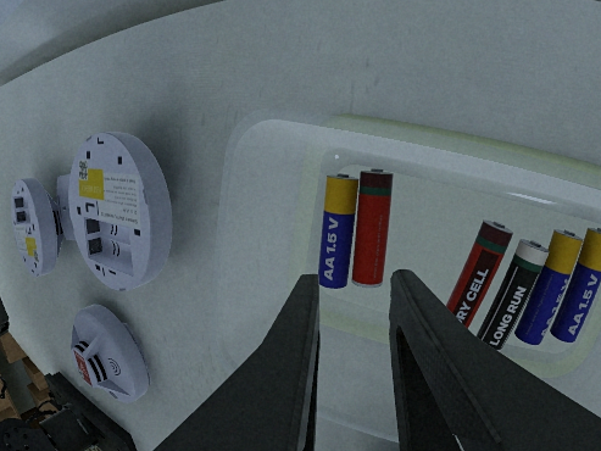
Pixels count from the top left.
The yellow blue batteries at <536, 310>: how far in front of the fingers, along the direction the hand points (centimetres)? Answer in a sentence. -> The along-axis distance from the fingertips to the yellow blue batteries at <536, 310> works out to 0.9 cm.
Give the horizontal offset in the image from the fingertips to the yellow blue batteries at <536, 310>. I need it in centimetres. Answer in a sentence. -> The left/right gap between the gripper fingers and the yellow blue batteries at <536, 310> measures 7.9 cm to the right.
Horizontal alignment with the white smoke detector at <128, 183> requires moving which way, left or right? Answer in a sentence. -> To reach the white smoke detector at <128, 183>, the hand has to go left.
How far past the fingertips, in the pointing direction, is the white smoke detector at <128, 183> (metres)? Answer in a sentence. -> Along the tool axis, the white smoke detector at <128, 183> sits beyond the tool tip by 0.073 m.
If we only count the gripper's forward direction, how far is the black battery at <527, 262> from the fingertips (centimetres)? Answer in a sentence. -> The remaining forward travel before the fingers are even with the black battery at <527, 262> is 1.9 cm.
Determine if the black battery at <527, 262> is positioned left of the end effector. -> no
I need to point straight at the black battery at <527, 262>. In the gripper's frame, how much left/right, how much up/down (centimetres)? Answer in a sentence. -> The alignment correction needed for the black battery at <527, 262> in the tool frame is 7.1 cm to the right and 1.3 cm down.
